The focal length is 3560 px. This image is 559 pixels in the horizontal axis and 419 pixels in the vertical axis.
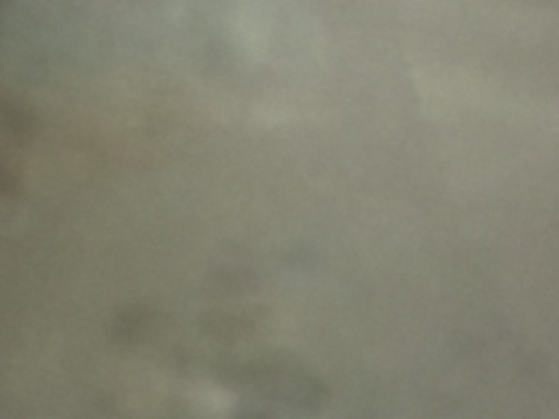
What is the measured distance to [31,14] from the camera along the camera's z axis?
5.681 feet

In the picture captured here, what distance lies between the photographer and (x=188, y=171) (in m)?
1.73

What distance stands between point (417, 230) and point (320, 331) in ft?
0.23

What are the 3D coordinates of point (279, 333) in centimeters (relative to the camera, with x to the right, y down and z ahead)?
(0.0, 6.0, 171.5)

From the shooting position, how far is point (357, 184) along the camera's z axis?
5.691 feet

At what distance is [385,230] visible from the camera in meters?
1.73

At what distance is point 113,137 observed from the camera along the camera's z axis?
1.72 m

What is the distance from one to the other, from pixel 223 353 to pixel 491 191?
155 mm

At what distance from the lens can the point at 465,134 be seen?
1.75 metres

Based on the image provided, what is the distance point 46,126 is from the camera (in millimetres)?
1721

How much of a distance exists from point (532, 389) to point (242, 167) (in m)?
0.18

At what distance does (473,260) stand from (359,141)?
0.08m

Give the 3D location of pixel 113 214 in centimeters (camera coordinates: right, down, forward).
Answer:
(-8.0, 0.3, 171.6)

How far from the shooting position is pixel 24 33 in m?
1.73

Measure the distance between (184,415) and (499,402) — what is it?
153 mm

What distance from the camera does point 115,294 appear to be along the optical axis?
1.71 metres

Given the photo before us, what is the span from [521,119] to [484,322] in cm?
10.3

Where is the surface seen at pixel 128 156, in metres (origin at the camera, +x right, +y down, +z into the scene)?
(-0.073, -0.026, 1.723)
